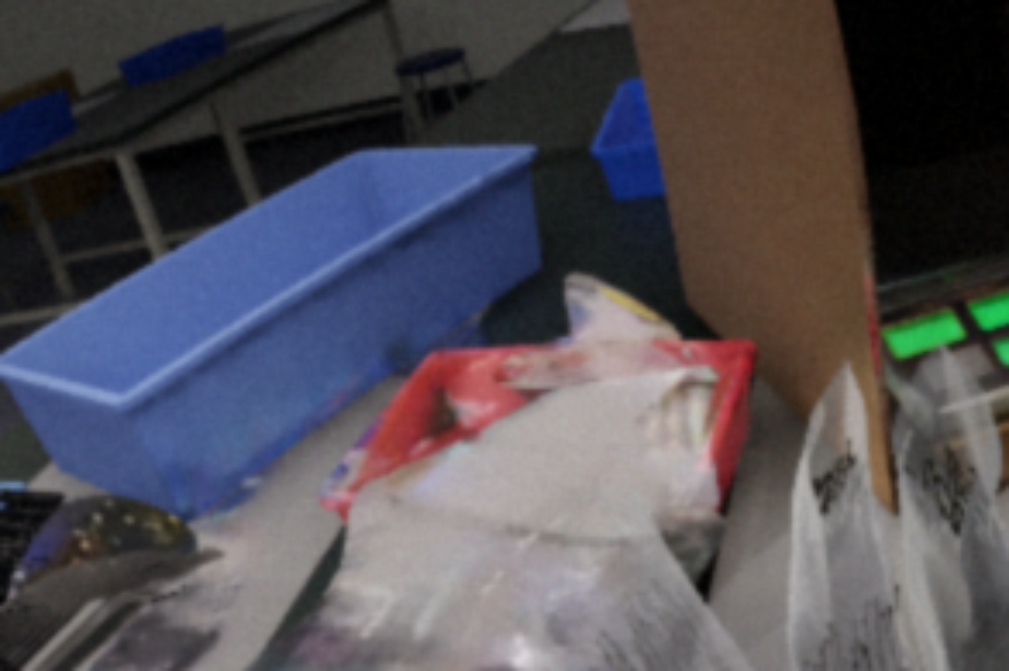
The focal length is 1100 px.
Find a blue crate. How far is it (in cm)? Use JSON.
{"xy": [315, 335], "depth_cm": 105.5}
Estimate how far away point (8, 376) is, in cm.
103.0
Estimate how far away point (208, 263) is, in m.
1.266
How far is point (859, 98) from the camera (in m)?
1.062
